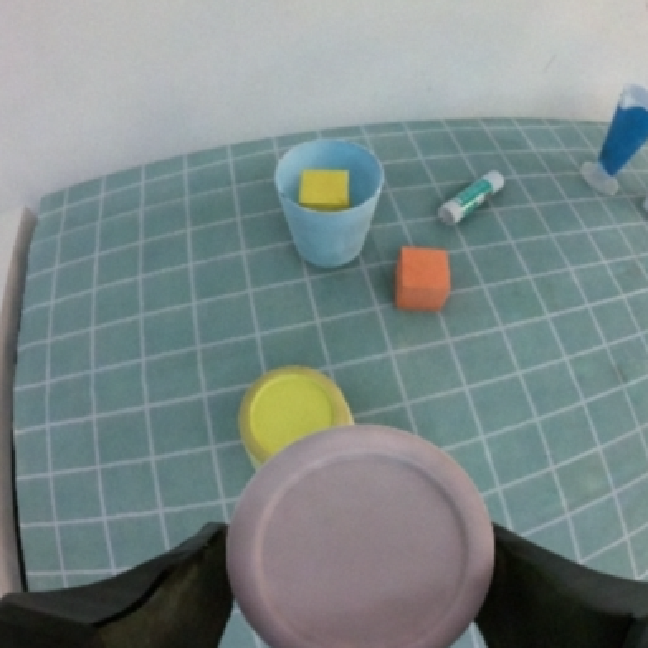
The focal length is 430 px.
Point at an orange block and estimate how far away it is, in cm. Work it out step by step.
Position in the image: (427, 270)
Opposite edges: (422, 248), (422, 310)
Apparent size = 310 - 248 = 62 px
Physical size ~ 4.8 cm
Depth = focal length * physical size / apparent size = 430 * 4.8 / 62 = 33.3 cm
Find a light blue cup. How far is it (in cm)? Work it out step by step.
Position in the image: (333, 242)
Opposite edges: (286, 216), (381, 184)
Apparent size = sqrt((381 - 286)**2 + (216 - 184)**2) = 100 px
Physical size ~ 7.2 cm
Depth = focal length * physical size / apparent size = 430 * 7.2 / 100 = 31.0 cm
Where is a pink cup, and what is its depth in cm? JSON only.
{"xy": [313, 529], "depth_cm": 7.9}
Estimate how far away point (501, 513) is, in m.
0.268
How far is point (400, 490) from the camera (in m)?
0.083
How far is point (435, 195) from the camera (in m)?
0.384
